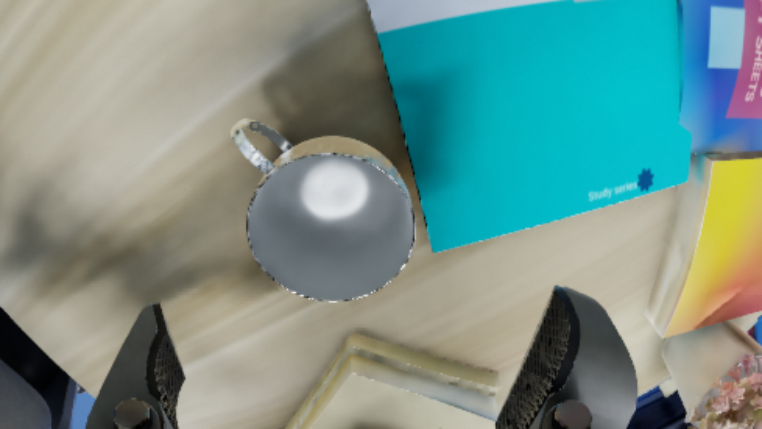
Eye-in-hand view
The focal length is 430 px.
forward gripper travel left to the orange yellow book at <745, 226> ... 0.099m.
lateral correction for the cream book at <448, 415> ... Right.
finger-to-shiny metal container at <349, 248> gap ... 0.122m.
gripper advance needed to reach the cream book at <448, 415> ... 0.071m.
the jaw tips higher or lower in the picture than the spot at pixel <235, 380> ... Higher.
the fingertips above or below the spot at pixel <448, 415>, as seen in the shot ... Above.
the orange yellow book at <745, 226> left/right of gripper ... Right.
